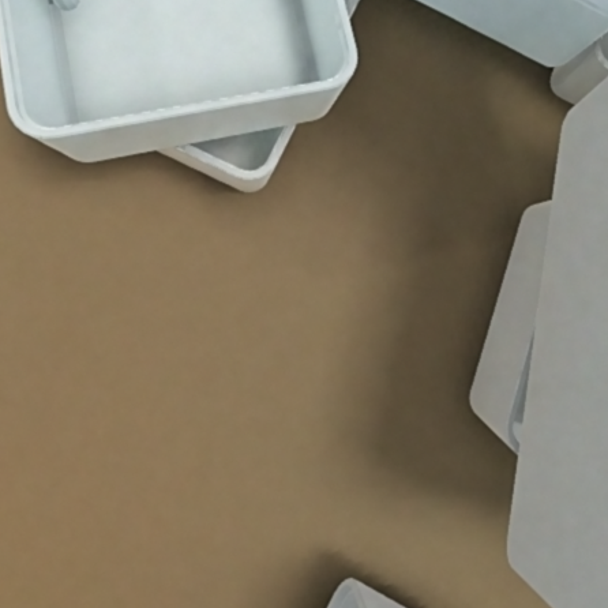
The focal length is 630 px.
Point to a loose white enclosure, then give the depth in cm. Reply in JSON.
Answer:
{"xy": [192, 19], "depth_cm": 12.0}

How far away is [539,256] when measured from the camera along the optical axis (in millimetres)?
130

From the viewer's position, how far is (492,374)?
13.9 cm

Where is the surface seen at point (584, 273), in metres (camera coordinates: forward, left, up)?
(0.102, -0.047, 0.006)

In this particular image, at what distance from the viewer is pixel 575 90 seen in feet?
0.475

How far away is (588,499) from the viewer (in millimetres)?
90

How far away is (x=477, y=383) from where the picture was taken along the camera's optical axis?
147 millimetres

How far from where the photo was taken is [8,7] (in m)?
0.095

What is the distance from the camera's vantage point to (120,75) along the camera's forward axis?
0.119 m

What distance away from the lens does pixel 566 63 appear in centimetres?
14.2

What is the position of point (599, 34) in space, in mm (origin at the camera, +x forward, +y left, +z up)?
(123, -65, 59)
